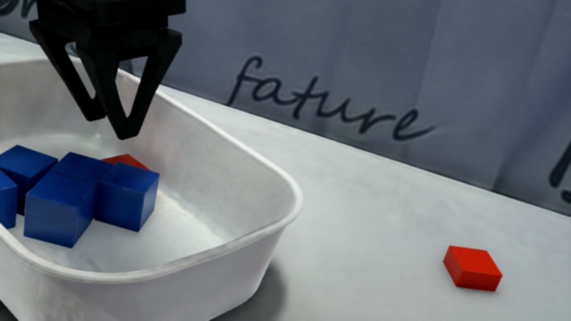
> Work out how far the blue block near (x=47, y=221) is from the camera's viewpoint. Measure in cm.
39.8
> Based on this photo, what's the distance between the blue block near (x=47, y=221) and the red block near (x=471, y=276)? Measure in cm.
28.9
> Range to pixel (x=130, y=33)? Measure in cm.
40.3
> i need the depth for pixel (x=63, y=151)
Measure in cm.
51.0
> Need depth of the red block near (x=471, y=276) from the camera. Measure in cm.
46.9
> How far from the camera would you say pixel (x=163, y=227) is? Measure in cm.
45.0
